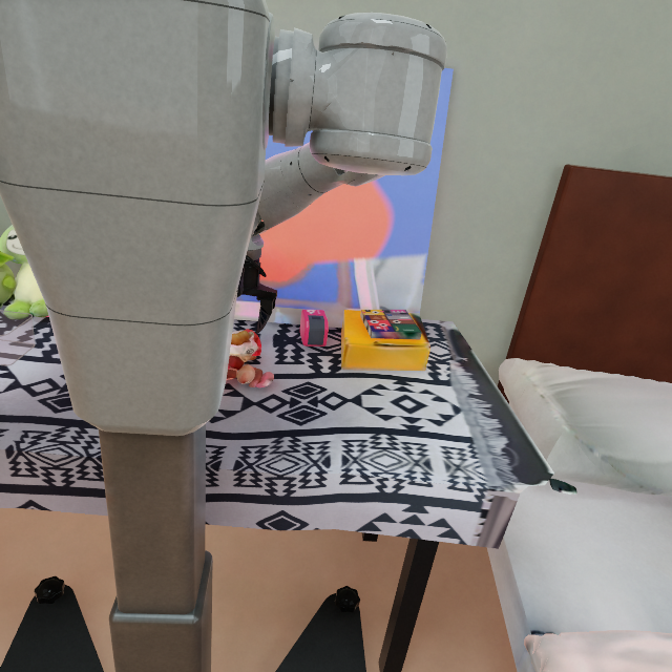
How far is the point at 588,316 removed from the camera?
140.5 centimetres

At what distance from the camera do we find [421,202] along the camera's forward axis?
46.79 inches

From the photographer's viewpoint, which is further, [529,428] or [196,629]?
[529,428]

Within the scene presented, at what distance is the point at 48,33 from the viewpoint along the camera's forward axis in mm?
345

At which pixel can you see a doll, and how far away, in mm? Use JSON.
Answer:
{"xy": [256, 374], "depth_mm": 986}

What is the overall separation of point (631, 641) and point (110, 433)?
922 mm

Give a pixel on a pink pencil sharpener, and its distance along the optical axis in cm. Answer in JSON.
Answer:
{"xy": [313, 320], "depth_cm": 112.4}

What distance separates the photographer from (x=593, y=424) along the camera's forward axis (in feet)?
4.02

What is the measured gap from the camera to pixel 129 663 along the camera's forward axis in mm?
700

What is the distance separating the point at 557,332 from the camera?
142.2cm

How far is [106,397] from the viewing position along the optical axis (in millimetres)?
495

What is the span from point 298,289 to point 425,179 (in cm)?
38.7

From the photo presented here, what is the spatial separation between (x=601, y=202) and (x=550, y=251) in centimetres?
16.1

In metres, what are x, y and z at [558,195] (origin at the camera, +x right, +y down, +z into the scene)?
(0.549, -0.346, 1.268)

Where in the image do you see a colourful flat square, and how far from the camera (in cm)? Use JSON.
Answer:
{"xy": [377, 328], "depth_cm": 108.4}

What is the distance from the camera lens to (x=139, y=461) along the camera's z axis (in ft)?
1.83

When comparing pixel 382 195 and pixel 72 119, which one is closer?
pixel 72 119

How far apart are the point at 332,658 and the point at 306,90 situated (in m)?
1.25

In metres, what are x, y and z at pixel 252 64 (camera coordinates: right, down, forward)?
(-0.062, -0.200, 0.379)

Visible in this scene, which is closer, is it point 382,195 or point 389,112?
point 389,112

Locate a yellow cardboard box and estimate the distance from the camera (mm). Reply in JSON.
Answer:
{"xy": [392, 356], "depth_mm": 1070}
